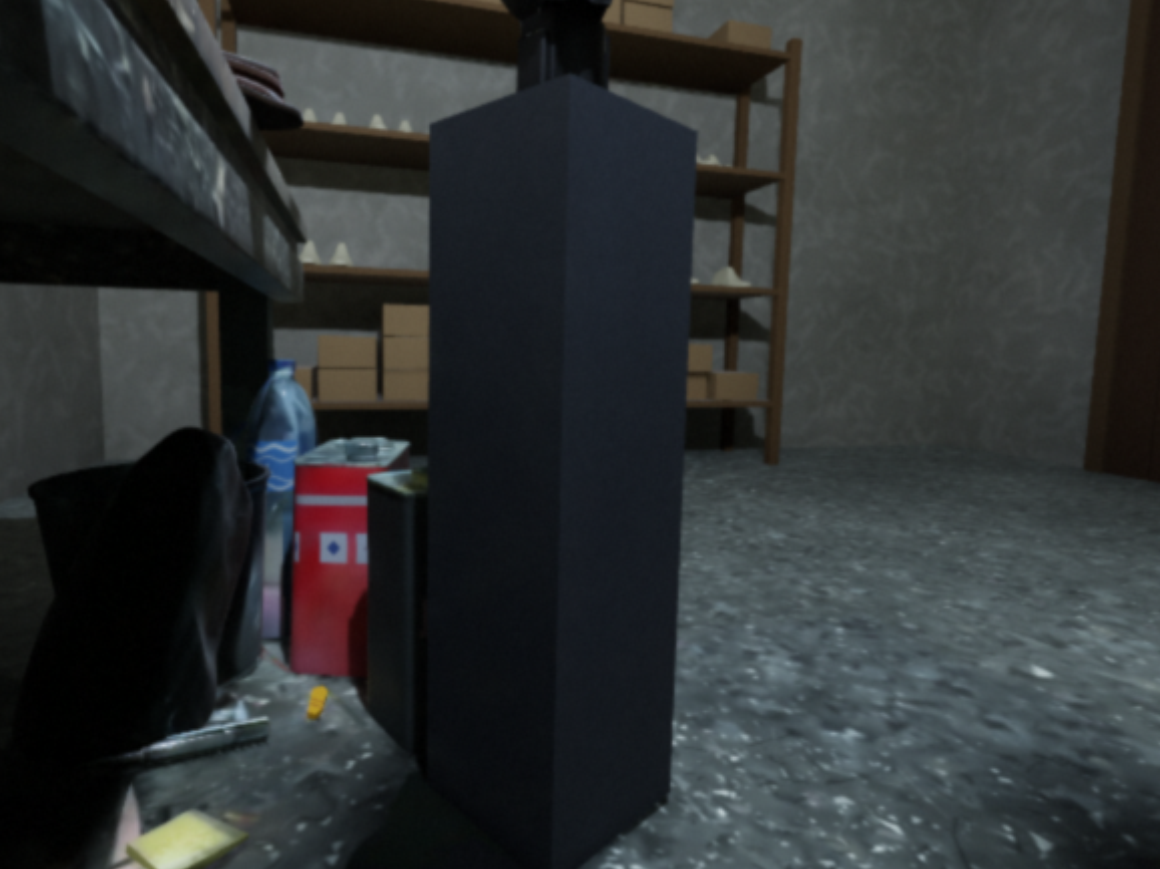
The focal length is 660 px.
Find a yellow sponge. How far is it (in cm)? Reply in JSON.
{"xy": [165, 867], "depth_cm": 41.0}
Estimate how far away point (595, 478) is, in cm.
43.3
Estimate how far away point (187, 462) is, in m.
0.510
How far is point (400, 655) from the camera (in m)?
0.568
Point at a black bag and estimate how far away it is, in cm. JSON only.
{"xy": [143, 609], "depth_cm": 50.2}
